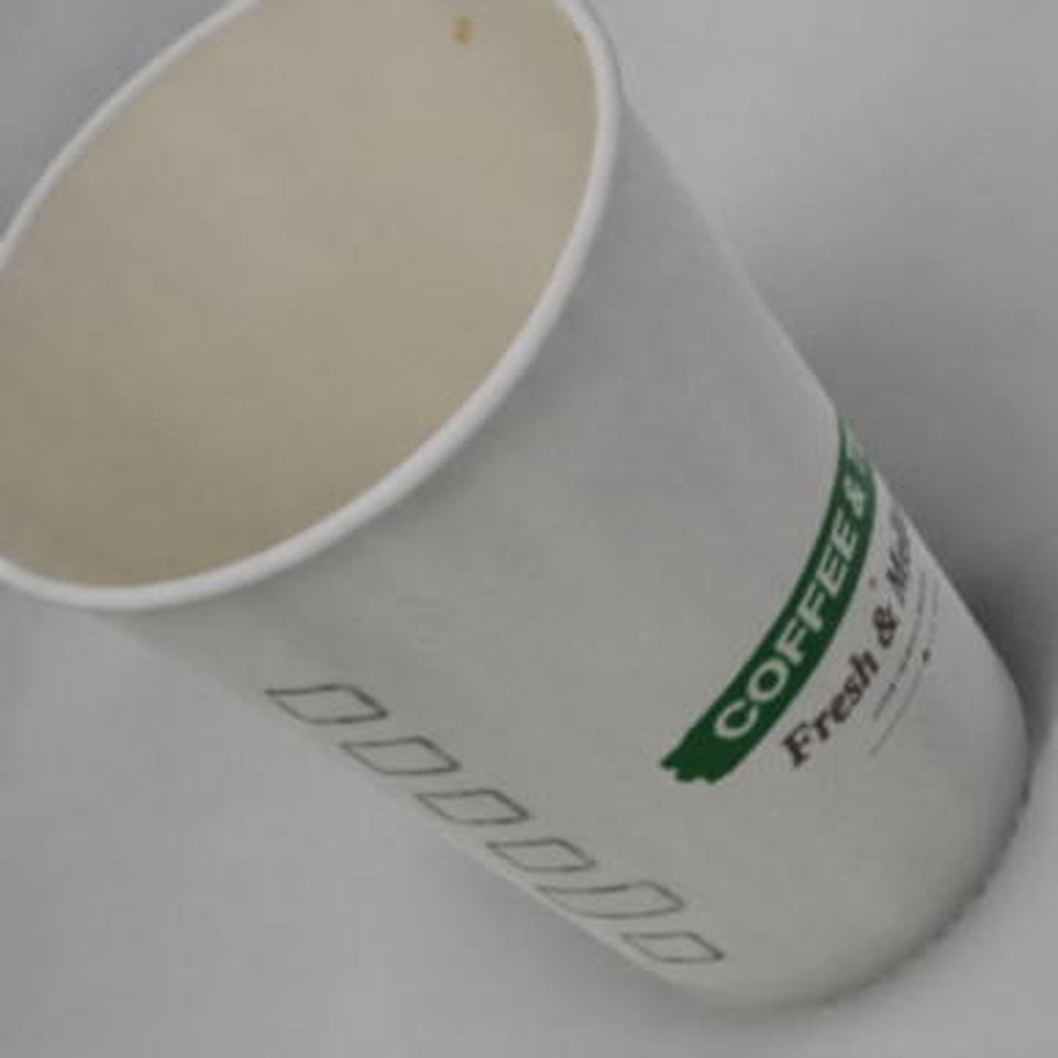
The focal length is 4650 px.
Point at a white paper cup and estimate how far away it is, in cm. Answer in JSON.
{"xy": [326, 444], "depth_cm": 54.8}
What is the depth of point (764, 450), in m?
0.497
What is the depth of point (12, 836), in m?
0.646
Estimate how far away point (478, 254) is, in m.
0.543
